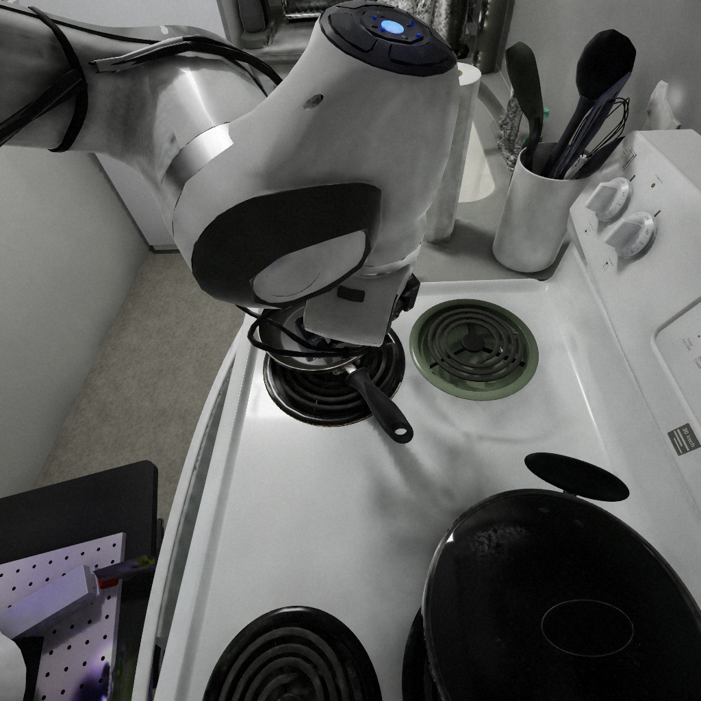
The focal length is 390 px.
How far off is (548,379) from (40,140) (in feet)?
2.09

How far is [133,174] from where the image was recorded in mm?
1867

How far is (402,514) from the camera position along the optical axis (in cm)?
50.3

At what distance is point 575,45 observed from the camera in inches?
31.72

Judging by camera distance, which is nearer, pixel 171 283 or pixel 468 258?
pixel 468 258

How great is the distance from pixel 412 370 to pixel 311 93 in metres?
0.49

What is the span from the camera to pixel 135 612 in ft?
1.97

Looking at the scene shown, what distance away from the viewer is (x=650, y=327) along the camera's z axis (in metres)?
0.43

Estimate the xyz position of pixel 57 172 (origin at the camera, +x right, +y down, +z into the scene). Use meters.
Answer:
(-1.253, -0.762, 1.661)

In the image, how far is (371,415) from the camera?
1.923 feet

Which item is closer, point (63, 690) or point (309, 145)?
point (309, 145)

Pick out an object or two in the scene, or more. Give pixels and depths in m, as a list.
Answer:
- dark blue utensil (589,132): 0.532 m
- oven door (158,586): 0.521 m
- black cooking pot (612,488): 0.394 m
- dark cylindrical bottle (487,59): 1.233 m
- dark green spatula (525,77): 0.609 m
- black ladle (617,60): 0.523 m

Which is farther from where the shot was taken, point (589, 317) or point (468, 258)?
point (468, 258)

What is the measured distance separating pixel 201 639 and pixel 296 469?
21.3cm

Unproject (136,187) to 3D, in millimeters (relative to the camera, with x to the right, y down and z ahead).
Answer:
(-1056, -806, 1920)

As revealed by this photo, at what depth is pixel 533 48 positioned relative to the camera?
3.315ft

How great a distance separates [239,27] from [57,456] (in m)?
1.89

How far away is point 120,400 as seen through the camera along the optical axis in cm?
171.4
